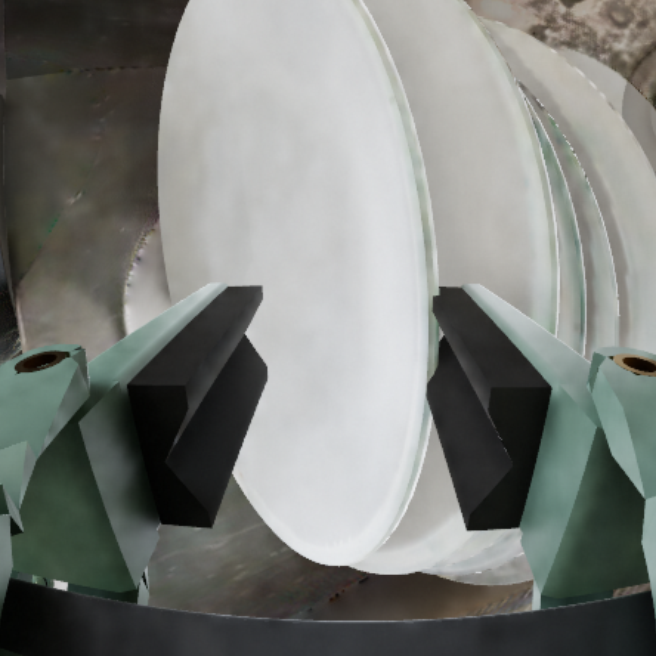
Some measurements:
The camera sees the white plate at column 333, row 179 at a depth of 14 cm.
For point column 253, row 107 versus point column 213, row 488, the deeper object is point column 253, row 107.
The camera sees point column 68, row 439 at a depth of 4 cm.
